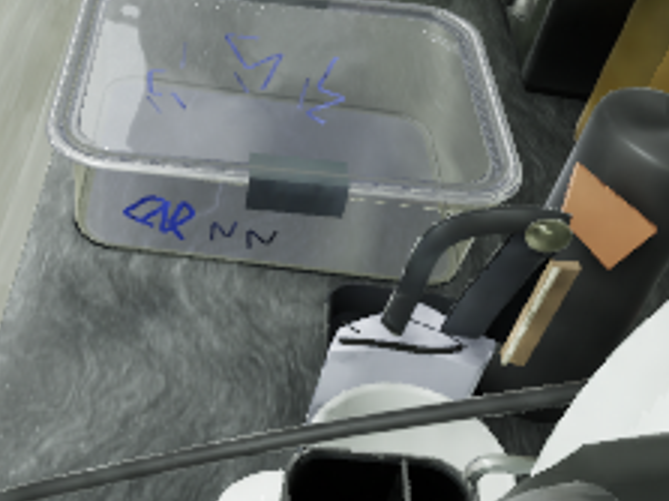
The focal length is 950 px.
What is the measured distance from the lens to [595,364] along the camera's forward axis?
1.631 ft

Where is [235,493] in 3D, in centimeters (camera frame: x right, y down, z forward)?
(-3.9, 9.5, 37.0)

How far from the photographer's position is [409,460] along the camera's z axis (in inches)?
11.34

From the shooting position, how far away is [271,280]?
561 mm

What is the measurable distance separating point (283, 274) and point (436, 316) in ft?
0.454

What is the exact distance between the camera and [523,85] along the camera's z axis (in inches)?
30.64

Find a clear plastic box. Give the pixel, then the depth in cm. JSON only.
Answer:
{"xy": [283, 109], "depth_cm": 55.5}

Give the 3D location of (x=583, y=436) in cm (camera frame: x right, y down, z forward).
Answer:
(6.0, 4.5, 23.8)

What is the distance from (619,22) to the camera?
28.82 inches

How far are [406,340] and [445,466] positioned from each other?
0.151m

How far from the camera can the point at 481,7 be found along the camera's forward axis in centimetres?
87.2

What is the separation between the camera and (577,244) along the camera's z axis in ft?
1.479

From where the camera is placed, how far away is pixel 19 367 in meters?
0.476
